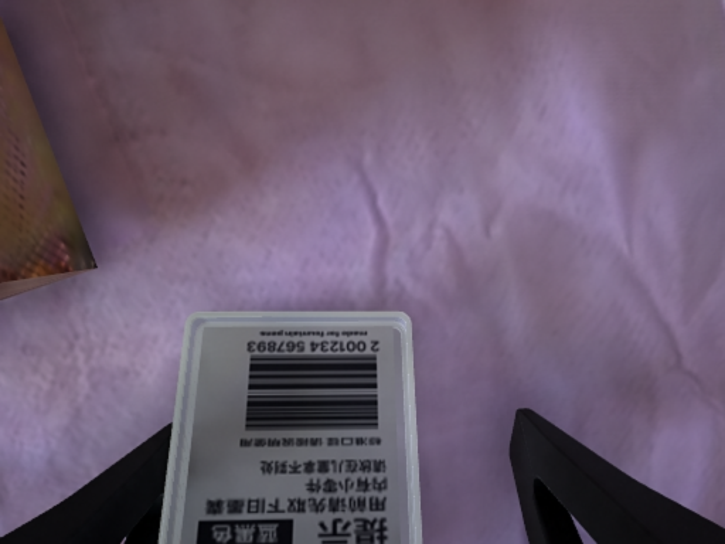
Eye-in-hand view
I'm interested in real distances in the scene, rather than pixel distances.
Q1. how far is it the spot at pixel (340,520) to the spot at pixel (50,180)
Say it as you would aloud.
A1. Nine centimetres.

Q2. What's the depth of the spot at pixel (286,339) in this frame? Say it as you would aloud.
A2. Eleven centimetres.

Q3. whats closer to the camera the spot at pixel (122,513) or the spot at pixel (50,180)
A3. The spot at pixel (122,513).

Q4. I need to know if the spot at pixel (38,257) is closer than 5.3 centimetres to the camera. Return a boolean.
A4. False

